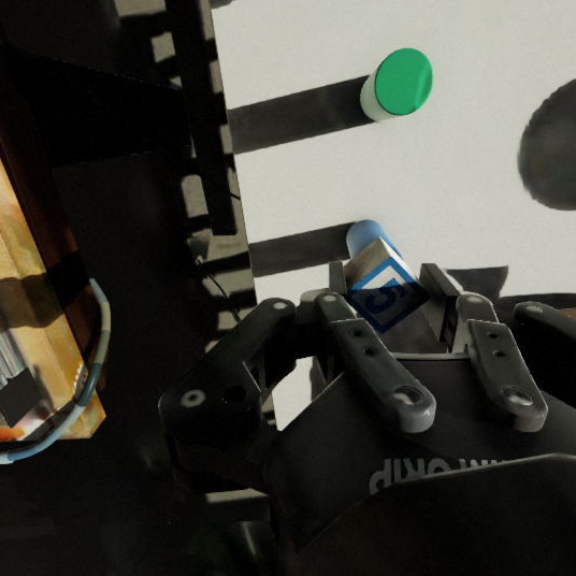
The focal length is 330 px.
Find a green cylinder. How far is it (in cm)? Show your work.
Location: (399, 91)
Edges: (377, 68), (421, 106)
Size in the image = sqrt((421 - 377)^2 + (106 - 68)^2) = 58 px
True size: about 2.8 cm
Distance = focal length * true size / size in the image = 330 * 2.8 / 58 = 15.9 cm
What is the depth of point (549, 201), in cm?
24.1
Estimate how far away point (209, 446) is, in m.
0.077
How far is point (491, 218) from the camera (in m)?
0.247
